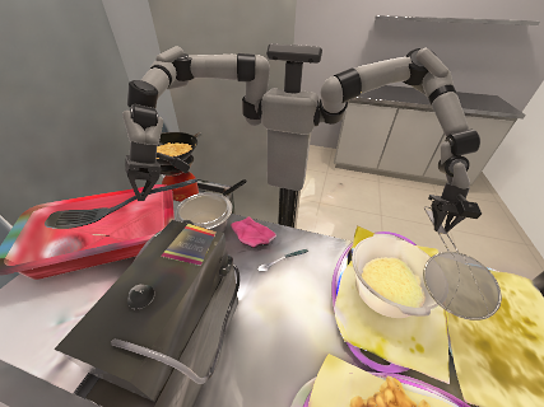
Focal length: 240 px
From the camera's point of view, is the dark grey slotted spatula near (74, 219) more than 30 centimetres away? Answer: Yep
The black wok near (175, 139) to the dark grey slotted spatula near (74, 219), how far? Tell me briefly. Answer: Roughly 104.6 centimetres.
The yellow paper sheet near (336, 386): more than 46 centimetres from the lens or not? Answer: Yep
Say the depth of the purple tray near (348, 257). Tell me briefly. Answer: 90.2 centimetres, roughly.
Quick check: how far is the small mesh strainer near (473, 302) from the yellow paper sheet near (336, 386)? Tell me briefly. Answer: roughly 38.1 centimetres
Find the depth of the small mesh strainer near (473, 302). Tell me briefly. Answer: Somewhere near 54.8 centimetres.
